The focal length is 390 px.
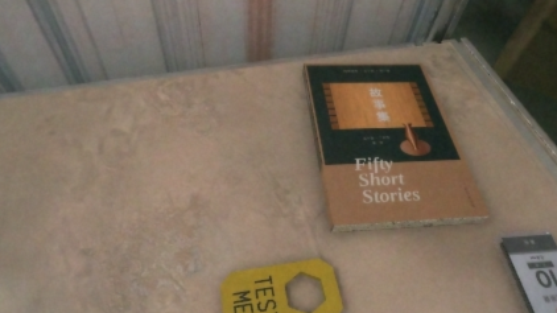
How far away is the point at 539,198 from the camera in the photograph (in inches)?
14.17

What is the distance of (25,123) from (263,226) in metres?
0.25

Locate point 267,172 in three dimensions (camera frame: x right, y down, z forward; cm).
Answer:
(-1.0, 1.5, 36.2)

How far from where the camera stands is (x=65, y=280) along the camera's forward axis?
29.3cm

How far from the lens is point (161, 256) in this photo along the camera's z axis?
0.31 m

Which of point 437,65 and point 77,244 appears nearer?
point 77,244

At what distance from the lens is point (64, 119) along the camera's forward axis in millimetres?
387

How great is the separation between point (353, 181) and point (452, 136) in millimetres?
121

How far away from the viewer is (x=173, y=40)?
480 mm

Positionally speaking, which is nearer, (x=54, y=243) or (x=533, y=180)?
(x=54, y=243)

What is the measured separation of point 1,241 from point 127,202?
94 millimetres

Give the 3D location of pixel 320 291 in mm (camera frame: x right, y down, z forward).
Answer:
(33, 105, 297)

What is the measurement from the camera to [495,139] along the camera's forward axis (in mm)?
403

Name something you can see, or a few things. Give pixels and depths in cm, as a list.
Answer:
- tag [260, 304]: 28.3 cm

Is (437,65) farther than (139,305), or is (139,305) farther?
(437,65)

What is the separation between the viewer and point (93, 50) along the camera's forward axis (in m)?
0.47

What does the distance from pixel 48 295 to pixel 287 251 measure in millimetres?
178

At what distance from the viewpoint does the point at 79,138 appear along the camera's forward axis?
37.5cm
